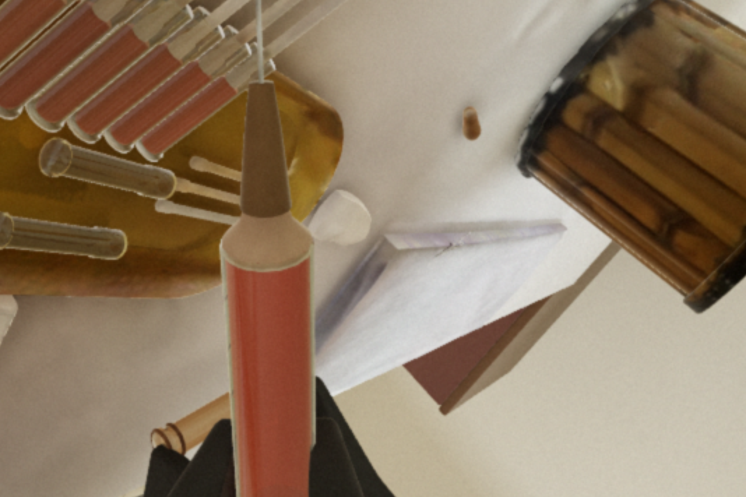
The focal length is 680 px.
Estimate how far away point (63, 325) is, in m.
0.232
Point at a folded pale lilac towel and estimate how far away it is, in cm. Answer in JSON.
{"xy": [414, 300], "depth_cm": 47.9}
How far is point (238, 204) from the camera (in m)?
0.253
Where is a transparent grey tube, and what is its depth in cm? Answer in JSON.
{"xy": [4, 228], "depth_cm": 17.0}
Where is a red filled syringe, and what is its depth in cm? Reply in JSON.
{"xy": [271, 239], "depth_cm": 7.3}
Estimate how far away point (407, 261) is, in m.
0.404
